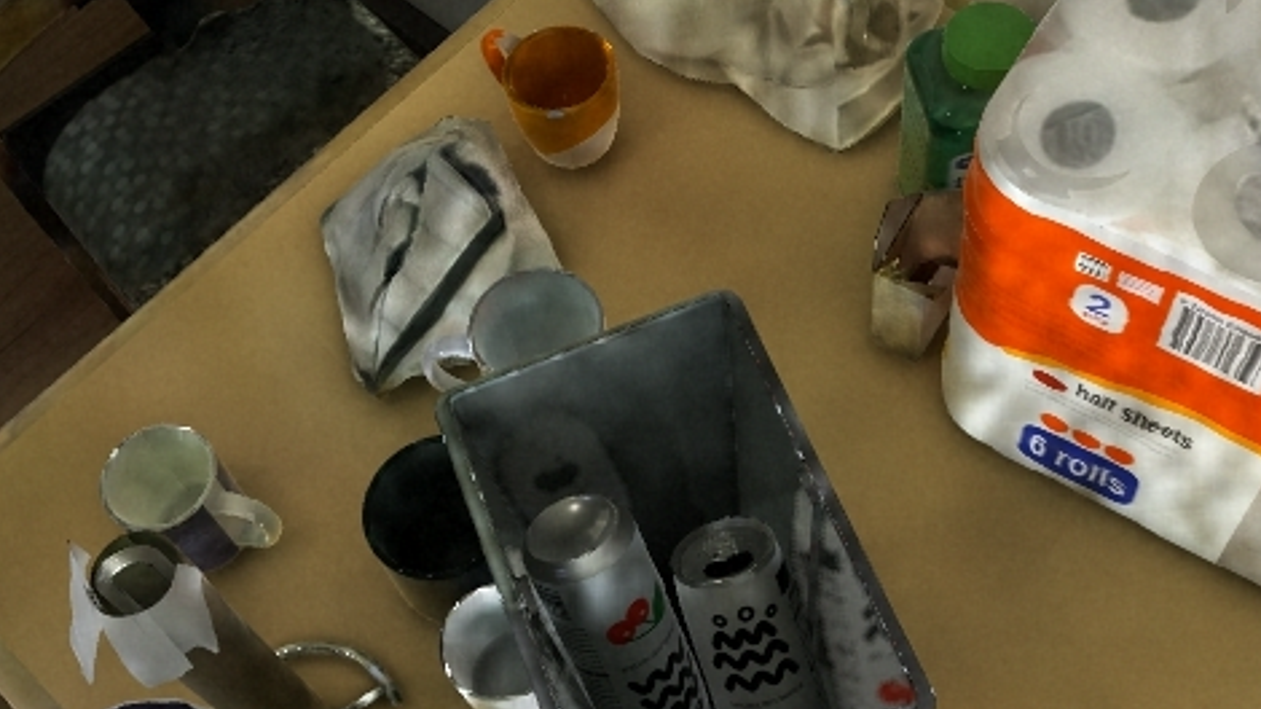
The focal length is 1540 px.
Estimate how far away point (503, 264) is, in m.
1.127
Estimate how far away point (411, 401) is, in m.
1.123
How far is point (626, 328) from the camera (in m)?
0.717
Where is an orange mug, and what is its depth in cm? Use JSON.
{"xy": [567, 76], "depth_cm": 119.9}
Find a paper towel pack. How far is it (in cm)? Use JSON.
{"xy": [1181, 347], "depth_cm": 83.3}
